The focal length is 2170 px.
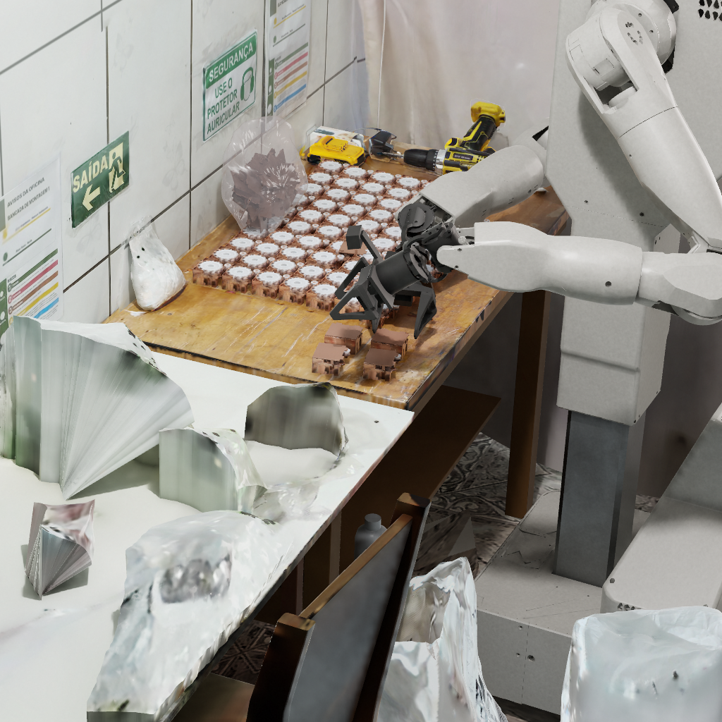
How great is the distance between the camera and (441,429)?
4.694 metres

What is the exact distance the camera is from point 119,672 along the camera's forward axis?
285.8 cm

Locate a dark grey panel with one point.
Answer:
(323, 648)

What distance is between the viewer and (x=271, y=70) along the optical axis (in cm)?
436.2

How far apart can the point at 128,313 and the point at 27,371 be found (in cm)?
54.5

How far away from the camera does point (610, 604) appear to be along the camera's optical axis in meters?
4.031

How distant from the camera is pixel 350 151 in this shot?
4555 millimetres

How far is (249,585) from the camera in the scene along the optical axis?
3.113 meters

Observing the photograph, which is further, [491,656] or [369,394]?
[491,656]

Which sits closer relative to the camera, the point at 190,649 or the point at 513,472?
the point at 190,649

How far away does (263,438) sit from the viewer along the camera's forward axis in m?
3.529

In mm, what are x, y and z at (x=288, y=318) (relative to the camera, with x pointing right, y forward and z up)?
(-132, 3931, 77)

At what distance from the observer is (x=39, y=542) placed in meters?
3.092

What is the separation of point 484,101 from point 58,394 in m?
1.553

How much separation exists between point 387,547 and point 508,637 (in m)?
1.041

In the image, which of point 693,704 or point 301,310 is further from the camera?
point 301,310

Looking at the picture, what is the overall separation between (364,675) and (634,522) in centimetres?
121.8

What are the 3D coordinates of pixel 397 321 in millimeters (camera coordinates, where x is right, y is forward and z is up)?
(66, 3938, 72)
